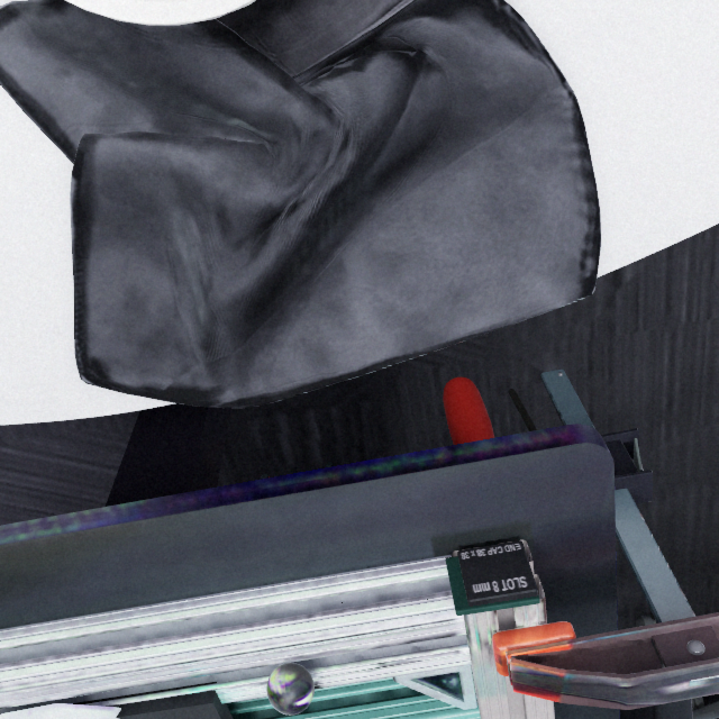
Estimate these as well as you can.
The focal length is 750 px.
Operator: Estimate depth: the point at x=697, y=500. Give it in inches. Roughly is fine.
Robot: 59 inches.
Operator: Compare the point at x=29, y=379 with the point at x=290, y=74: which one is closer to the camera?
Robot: The point at x=290, y=74.
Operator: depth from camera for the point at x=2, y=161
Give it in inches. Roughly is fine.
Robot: 14 inches.
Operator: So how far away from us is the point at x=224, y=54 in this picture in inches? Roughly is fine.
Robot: 13 inches.
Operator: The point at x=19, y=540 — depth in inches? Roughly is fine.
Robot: 14 inches.
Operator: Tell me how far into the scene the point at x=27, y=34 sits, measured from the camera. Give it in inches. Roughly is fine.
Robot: 13 inches.
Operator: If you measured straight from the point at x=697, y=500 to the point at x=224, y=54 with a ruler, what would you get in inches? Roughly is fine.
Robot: 57 inches.
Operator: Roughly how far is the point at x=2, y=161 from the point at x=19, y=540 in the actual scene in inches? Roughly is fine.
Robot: 7 inches.
